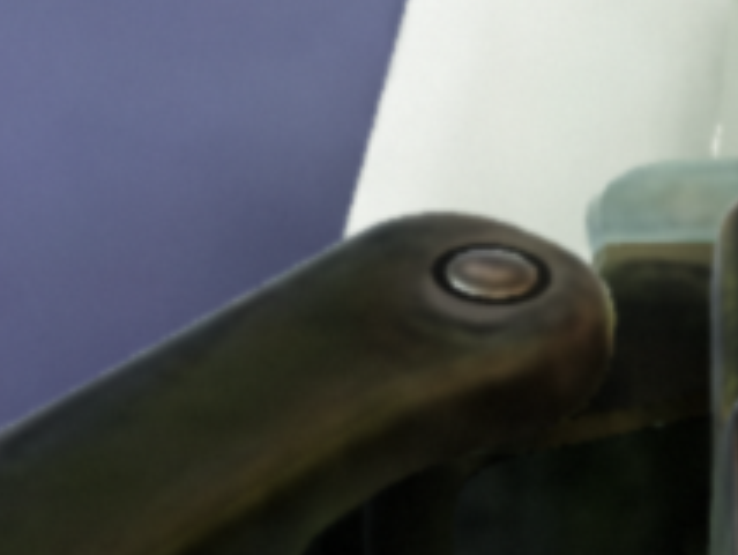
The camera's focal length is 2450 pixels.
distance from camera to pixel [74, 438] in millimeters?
105mm
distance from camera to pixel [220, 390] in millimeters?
108mm
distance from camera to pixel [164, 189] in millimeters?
173mm
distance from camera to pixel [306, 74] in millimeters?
176mm
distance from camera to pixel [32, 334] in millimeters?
170mm
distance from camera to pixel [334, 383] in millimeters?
109mm
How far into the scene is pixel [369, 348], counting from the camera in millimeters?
111mm
